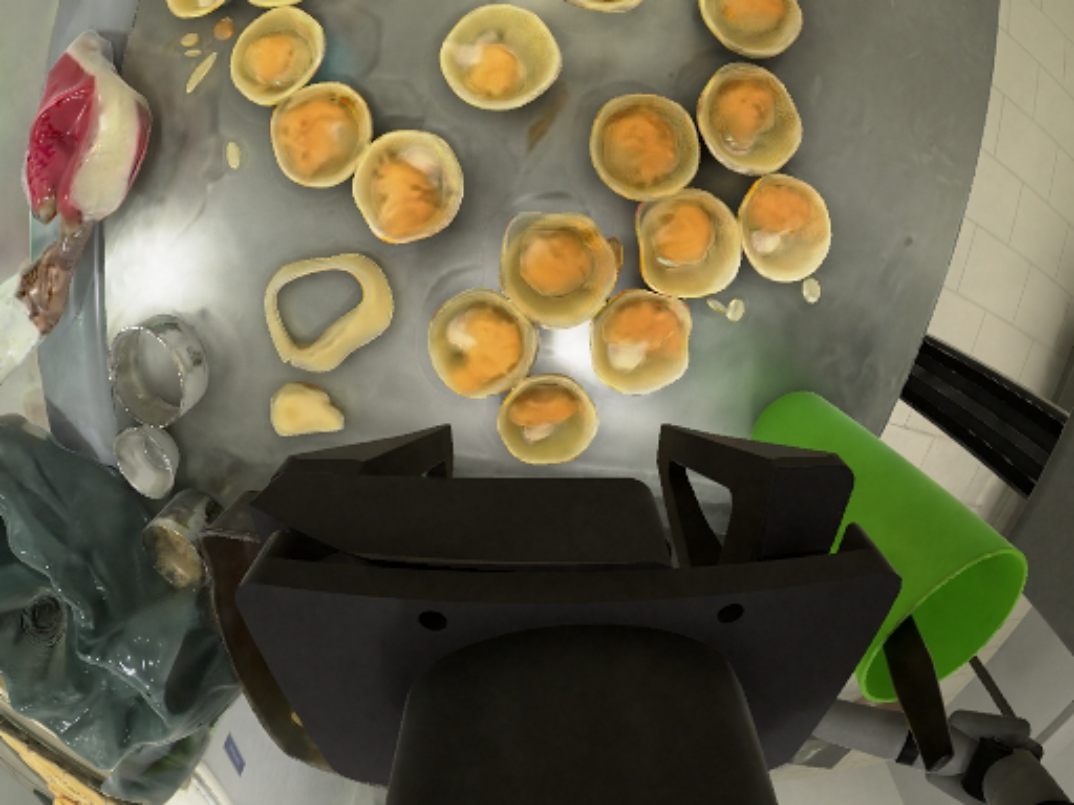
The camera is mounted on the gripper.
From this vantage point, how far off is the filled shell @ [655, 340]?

24.6 centimeters

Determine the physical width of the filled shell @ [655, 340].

4.9 centimeters

